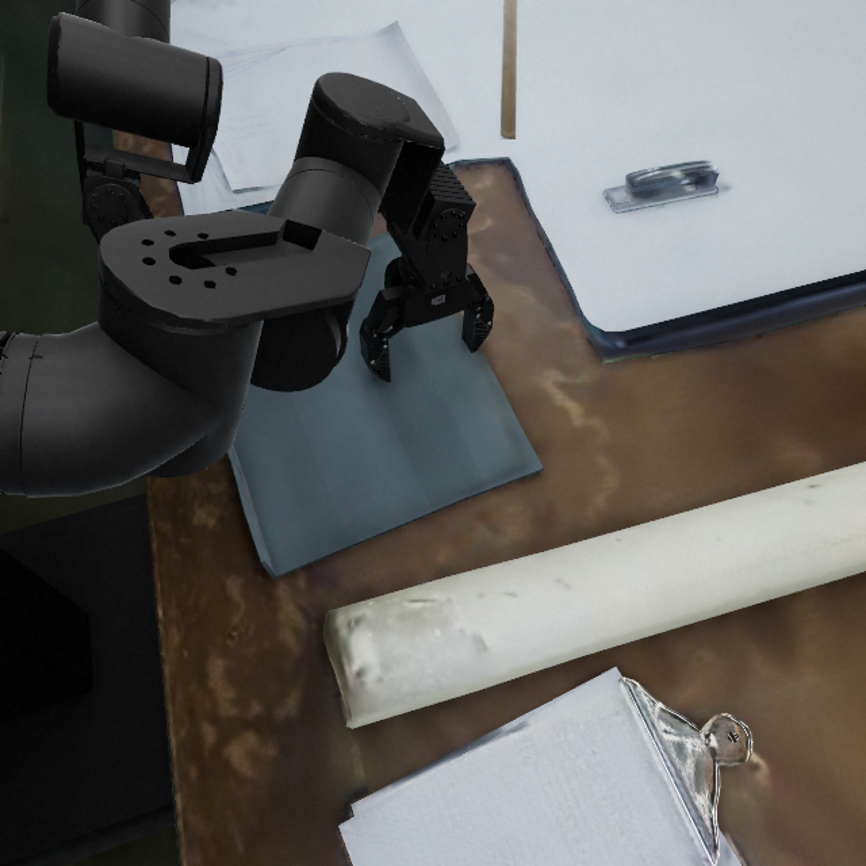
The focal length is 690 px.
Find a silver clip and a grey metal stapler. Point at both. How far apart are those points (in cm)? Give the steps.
Silver clip: pixel (662, 731), depth ≈ 58.0 cm
Grey metal stapler: pixel (651, 183), depth ≈ 92.8 cm
Offset across the image ≈ 59.3 cm
Depth offset = 92.8 − 58.0 = 34.8 cm
Distance = √(offset across the image² + depth offset²) = √(59.3² + 34.8²) = 68.8 cm
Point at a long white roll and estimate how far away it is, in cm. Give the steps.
Pixel: (453, 652)
Edge pixels: (589, 538), (620, 645)
Size in pixels = √((620 − 589)² + (645 − 538)²) = 111 px
True size ≈ 9.2 cm
Distance from the camera = focal length × true size / size in pixels = 690 × 9.2 / 111 = 57.2 cm
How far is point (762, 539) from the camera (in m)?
0.589
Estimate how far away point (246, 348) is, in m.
0.340
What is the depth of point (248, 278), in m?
0.328
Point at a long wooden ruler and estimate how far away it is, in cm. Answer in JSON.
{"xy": [508, 27], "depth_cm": 119.5}
